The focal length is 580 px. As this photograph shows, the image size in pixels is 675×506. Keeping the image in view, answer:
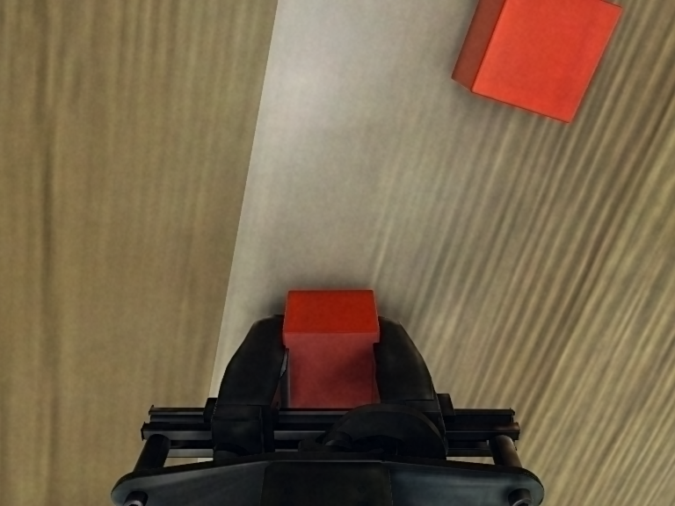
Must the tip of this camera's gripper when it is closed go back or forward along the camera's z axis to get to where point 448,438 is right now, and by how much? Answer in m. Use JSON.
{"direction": "back", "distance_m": 0.044}

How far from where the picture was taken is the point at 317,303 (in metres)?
0.19

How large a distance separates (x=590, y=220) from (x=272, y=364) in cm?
11.3

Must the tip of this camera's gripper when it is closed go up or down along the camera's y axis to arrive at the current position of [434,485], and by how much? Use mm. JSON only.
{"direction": "down", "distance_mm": 24}

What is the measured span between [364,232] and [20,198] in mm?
112

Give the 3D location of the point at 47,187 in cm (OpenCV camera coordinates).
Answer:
(-9.3, -2.1, 18.7)

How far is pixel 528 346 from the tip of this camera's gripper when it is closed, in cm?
7.3

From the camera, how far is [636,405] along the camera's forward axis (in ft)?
0.73

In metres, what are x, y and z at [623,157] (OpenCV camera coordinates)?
(0.090, -0.030, 0.185)

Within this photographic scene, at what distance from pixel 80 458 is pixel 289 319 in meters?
0.12

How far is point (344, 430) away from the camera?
14.3cm

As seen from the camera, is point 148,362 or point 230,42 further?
point 148,362

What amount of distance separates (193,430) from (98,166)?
0.09 m

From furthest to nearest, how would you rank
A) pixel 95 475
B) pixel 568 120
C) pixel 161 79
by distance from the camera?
1. pixel 95 475
2. pixel 161 79
3. pixel 568 120

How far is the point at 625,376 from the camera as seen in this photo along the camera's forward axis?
0.22m

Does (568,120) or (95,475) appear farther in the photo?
(95,475)

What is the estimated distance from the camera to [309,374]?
181mm

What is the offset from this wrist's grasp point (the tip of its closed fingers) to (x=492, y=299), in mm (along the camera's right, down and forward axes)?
(56, -14, 5)

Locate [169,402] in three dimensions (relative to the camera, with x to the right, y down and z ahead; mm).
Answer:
(-64, 57, 221)

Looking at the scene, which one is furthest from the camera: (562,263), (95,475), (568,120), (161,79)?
(95,475)

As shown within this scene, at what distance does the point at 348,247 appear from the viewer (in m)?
0.20

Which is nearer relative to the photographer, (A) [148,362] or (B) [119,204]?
(B) [119,204]

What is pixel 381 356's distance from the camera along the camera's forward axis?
0.17 metres

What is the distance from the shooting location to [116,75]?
0.570 ft

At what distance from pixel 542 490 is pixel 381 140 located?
0.351ft

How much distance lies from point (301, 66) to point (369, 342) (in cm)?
8.5

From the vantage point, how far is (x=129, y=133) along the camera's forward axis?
7.11 inches
